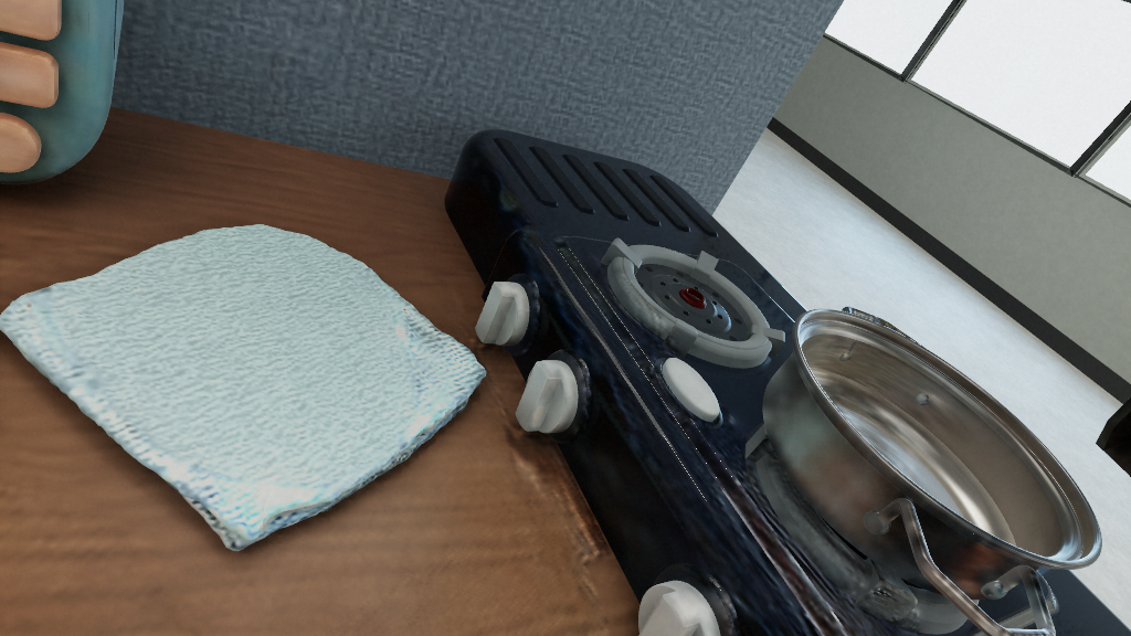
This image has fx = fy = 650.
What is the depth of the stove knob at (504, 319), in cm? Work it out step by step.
Physical span: about 2.8 cm
Edges: (494, 343), (519, 284)
Span in the image = sqrt((519 - 494)^2 + (343 - 284)^2) = 64 px
Depth = focal length * physical span / span in the image = 650 * 2.8 / 64 = 28.4 cm
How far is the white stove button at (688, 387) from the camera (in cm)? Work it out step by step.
Physical span: about 2.7 cm
Edges: (664, 363), (717, 416)
Span in the image = sqrt((717 - 664)^2 + (416 - 363)^2) = 75 px
Depth = focal length * physical span / span in the image = 650 * 2.7 / 75 = 23.4 cm
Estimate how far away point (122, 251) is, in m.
0.239
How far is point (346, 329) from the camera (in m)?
0.247
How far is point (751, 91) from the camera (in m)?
0.479
